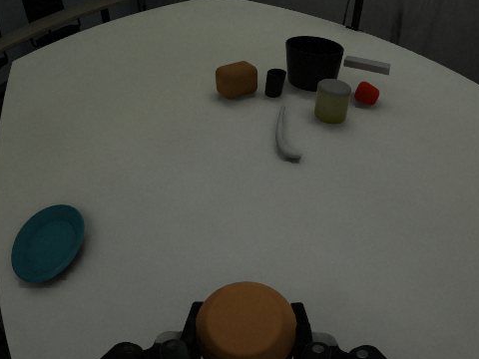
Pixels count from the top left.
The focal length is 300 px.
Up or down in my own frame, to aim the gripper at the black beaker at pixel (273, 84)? Move the gripper up.
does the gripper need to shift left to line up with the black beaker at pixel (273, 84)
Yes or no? No
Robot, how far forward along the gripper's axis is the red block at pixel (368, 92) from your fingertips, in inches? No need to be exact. About 11 in.
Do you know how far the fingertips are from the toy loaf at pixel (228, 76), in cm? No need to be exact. 34 cm.
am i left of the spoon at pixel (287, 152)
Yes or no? Yes
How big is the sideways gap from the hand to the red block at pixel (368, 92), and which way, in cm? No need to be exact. 17 cm right, more or less.
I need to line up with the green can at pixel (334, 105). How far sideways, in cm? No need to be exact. 11 cm right.
